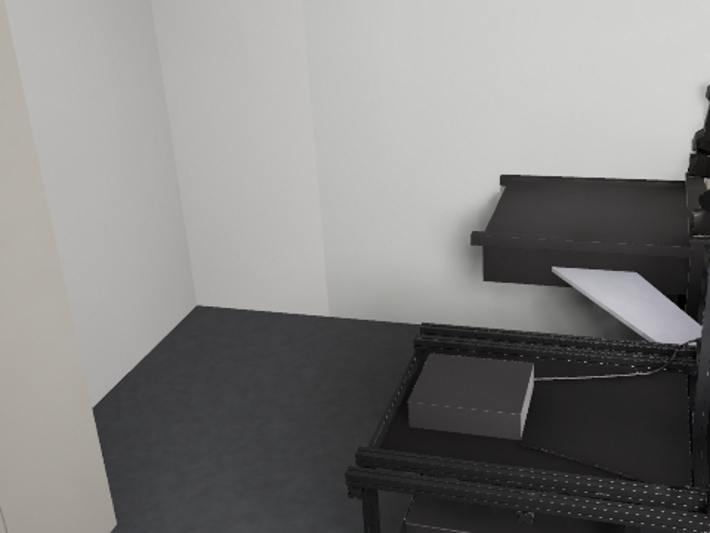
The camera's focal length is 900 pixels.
<question>Need the closer of the spot at x=629, y=347 and the spot at x=303, y=504 to the camera.</question>
<answer>spot at x=629, y=347</answer>
<question>The spot at x=629, y=347 is how far from the spot at x=303, y=504? I need it in centimeters.</question>
<answer>128</answer>
<question>Between the spot at x=540, y=264 and the spot at x=432, y=489, what's closest to the camera?</question>
<answer>spot at x=432, y=489</answer>
<question>What depth does the camera see the spot at x=589, y=126 at? I need it in centimeters.</question>
<answer>356</answer>
